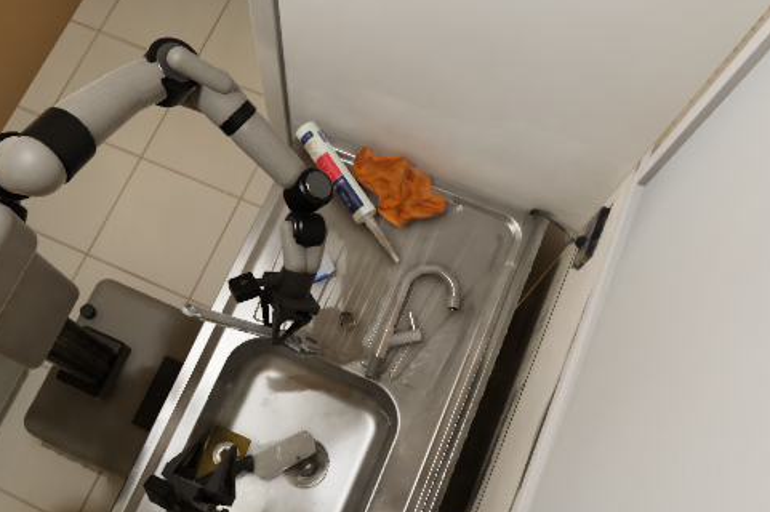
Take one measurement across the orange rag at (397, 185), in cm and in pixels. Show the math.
Actual size ≈ 16.6 cm
Opposite edges: (373, 150), (420, 217)
Size in the image = √((420 − 373)² + (217 − 150)²) = 82 px
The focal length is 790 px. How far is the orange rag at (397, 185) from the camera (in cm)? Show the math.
Distance = focal length × actual size / size in the image = 790 × 16.6 / 82 = 159.9 cm
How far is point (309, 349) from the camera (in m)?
1.358
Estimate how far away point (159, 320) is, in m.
2.191
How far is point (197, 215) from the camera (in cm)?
249.3
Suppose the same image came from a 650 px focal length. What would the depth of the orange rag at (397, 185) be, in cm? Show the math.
Distance = focal length × actual size / size in the image = 650 × 16.6 / 82 = 131.6 cm
